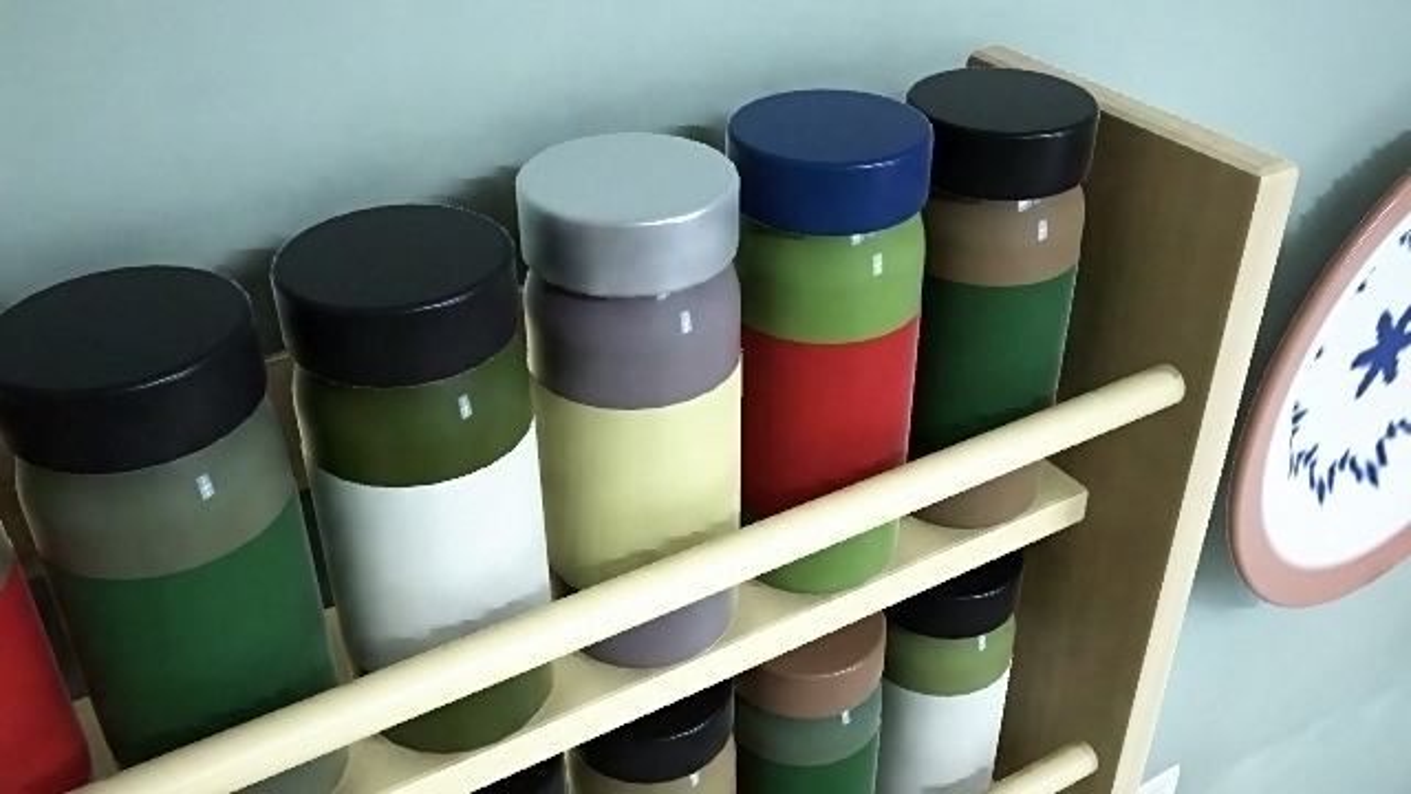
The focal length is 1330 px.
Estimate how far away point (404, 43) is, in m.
0.266
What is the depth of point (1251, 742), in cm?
66.7
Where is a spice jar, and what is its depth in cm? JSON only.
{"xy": [378, 400], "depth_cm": 23.3}
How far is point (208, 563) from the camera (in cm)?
22.3
